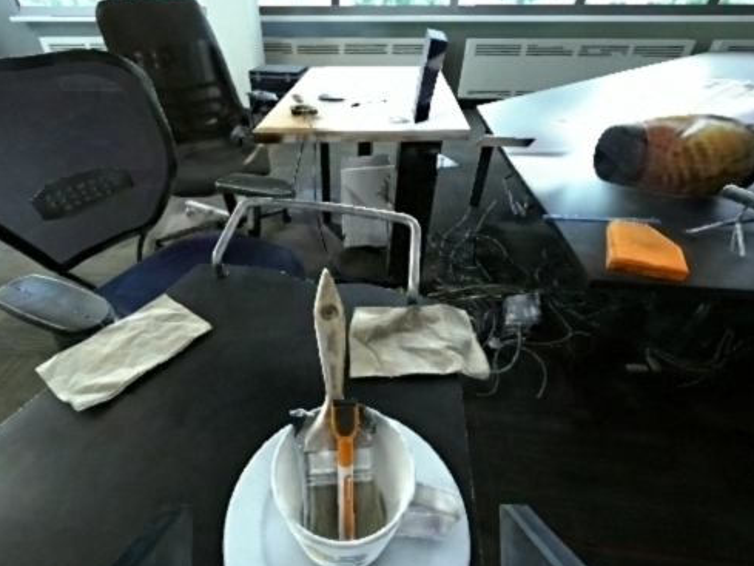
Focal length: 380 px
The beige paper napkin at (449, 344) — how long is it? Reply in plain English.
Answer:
I'd say 15.9 cm.
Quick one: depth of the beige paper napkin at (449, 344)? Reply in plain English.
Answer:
Roughly 44.6 cm from the viewpoint.
